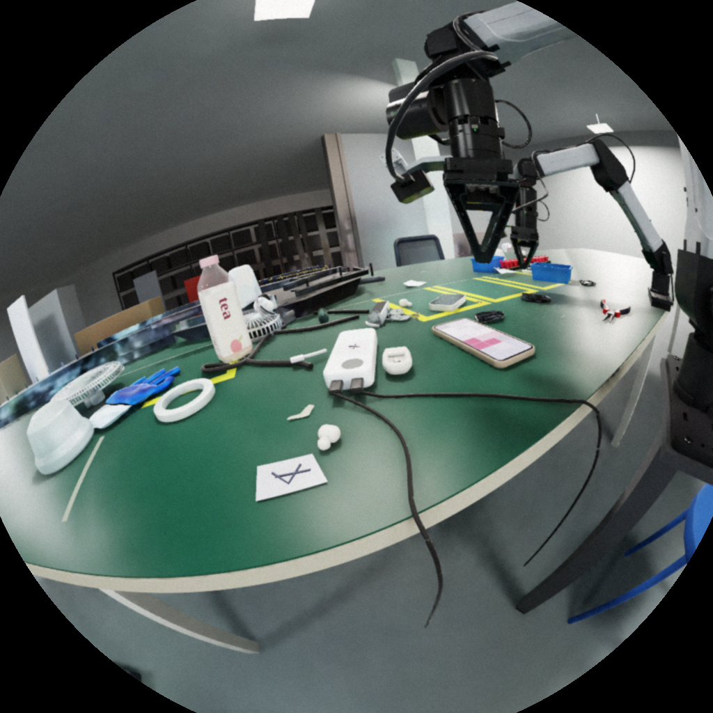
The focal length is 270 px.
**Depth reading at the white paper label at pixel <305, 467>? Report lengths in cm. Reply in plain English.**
The camera is separated from the white paper label at pixel <305, 467> by 21.5 cm.

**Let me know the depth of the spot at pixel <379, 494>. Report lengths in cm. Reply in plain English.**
In camera coordinates, the spot at pixel <379, 494> has a depth of 18.1 cm.

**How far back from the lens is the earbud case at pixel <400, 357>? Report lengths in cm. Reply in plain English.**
The distance between the lens and the earbud case at pixel <400, 357> is 34.9 cm.

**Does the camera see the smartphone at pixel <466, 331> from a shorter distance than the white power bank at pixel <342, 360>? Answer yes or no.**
No.

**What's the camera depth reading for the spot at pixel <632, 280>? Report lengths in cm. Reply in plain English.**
From where the picture was taken, the spot at pixel <632, 280> is about 62.6 cm away.

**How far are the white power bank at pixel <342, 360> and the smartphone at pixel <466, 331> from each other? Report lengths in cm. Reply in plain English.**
The distance separating the white power bank at pixel <342, 360> and the smartphone at pixel <466, 331> is roughly 20.4 cm.

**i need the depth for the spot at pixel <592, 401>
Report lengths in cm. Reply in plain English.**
The photo places the spot at pixel <592, 401> at a depth of 21.8 cm.

